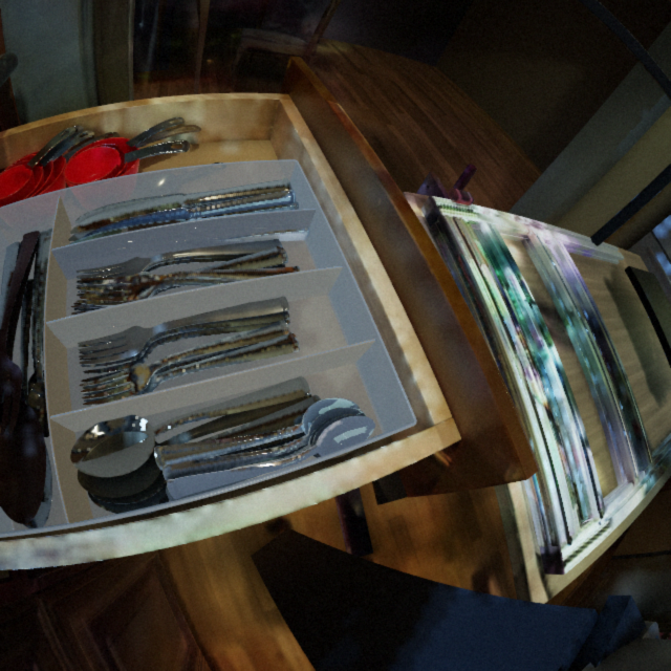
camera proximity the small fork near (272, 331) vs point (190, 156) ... The small fork near (272, 331)
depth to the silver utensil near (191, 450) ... 8.2 inches
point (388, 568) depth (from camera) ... 13.3 inches
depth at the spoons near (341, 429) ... 9.9 inches
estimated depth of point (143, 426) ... 8.3 inches
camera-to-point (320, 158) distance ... 12.6 inches
